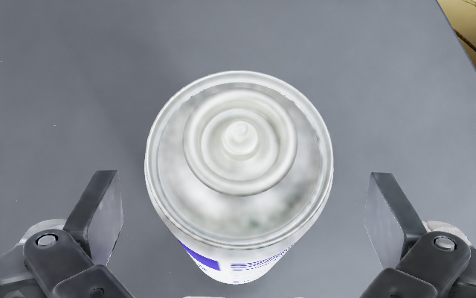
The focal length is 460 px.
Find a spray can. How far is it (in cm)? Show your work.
Location: (259, 152)
Endpoints: (171, 232), (306, 97)
Apparent size = √((306 - 171)² + (232 - 97)²) = 191 px
Real size ≈ 5.9 cm
Distance = focal length × real size / apparent size = 460 × 5.9 / 191 = 14.2 cm
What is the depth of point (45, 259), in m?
0.109
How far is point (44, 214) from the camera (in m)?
0.301
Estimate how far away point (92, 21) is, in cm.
35.0
